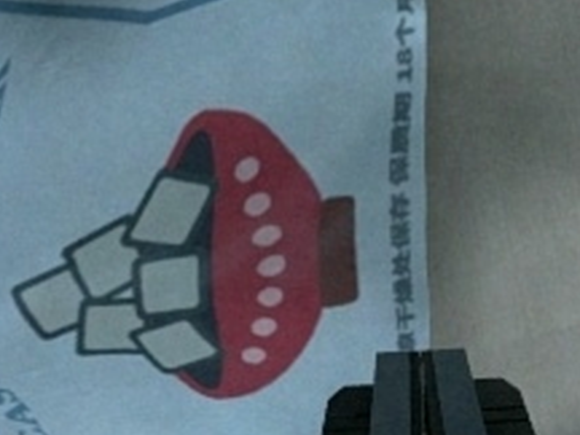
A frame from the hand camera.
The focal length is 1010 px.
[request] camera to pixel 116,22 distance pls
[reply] 7.7 inches
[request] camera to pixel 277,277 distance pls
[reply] 7.6 inches
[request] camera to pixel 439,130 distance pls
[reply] 9.4 inches
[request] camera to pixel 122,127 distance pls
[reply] 7.5 inches
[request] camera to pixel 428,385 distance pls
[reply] 5.5 inches
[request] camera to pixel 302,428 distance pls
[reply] 8.2 inches
